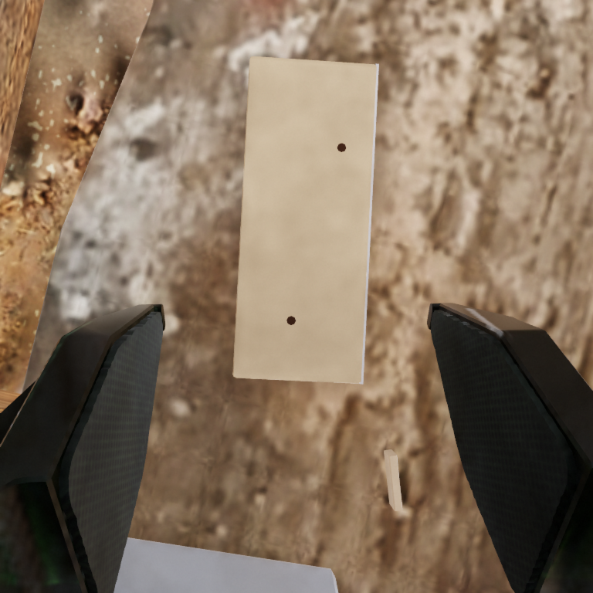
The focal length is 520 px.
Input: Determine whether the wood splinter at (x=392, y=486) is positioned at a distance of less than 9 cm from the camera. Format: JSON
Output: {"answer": false}
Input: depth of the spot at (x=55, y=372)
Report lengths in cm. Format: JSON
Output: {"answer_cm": 6.7}
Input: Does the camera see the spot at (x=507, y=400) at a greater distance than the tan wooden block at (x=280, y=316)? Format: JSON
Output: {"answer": false}
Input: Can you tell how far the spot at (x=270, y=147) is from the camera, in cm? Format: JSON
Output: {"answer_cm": 11.3}
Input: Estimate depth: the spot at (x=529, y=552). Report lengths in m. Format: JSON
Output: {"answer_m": 0.067}
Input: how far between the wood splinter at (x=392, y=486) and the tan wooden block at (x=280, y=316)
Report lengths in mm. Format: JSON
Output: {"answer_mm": 48}
